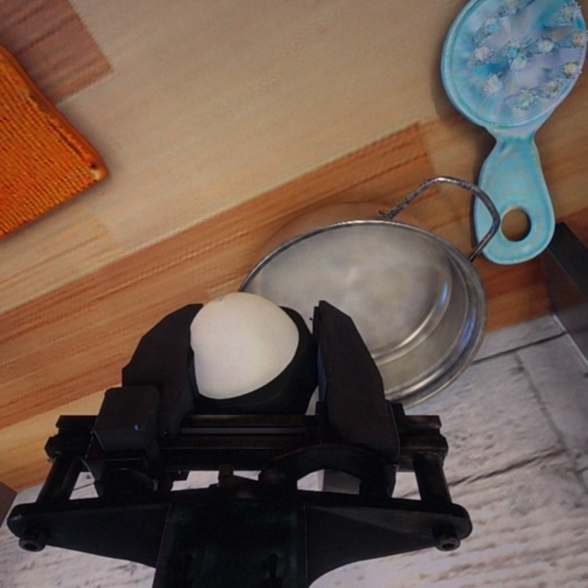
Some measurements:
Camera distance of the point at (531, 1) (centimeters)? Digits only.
12.7
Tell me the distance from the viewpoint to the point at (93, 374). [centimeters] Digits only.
23.4
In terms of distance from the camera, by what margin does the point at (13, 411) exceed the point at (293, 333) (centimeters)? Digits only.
11.9
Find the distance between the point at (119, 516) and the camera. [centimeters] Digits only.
10.0
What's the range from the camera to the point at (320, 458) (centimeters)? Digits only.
10.3
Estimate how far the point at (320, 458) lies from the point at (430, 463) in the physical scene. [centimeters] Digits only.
2.9
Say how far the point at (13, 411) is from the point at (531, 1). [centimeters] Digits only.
28.1
